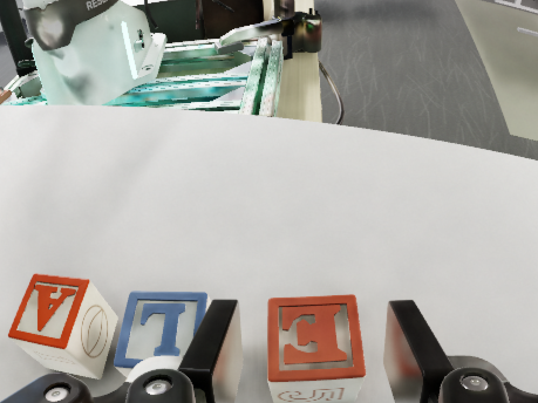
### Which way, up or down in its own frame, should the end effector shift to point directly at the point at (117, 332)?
down

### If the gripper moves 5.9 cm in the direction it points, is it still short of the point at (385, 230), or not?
yes

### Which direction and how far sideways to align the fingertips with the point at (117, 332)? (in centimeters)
8.3 cm to the left

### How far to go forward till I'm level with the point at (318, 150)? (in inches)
around 5.4 in

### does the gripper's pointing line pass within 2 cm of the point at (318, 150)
no

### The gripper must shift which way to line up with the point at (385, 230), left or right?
right

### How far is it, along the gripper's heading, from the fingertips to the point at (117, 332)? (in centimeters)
around 3.7 cm

